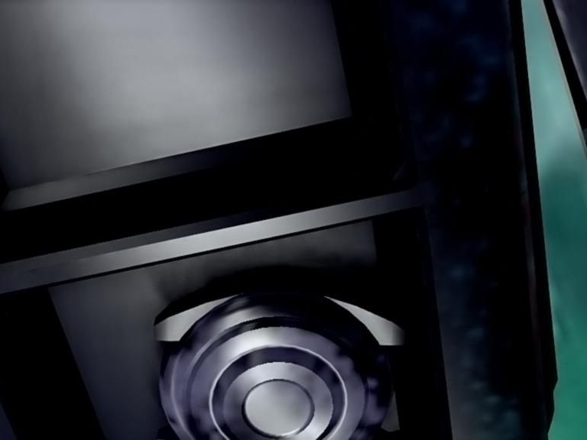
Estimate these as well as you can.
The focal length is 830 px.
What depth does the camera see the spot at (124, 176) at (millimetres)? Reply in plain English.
The spot at (124, 176) has a depth from the camera of 129mm.
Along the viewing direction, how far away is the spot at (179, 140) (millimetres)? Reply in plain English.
The spot at (179, 140) sits 128mm from the camera.
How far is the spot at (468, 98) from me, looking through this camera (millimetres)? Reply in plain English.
The picture puts the spot at (468, 98) at a depth of 110mm.
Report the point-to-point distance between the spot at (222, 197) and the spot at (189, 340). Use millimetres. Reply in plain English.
A straight line from the spot at (222, 197) to the spot at (189, 340) would be 26mm long.
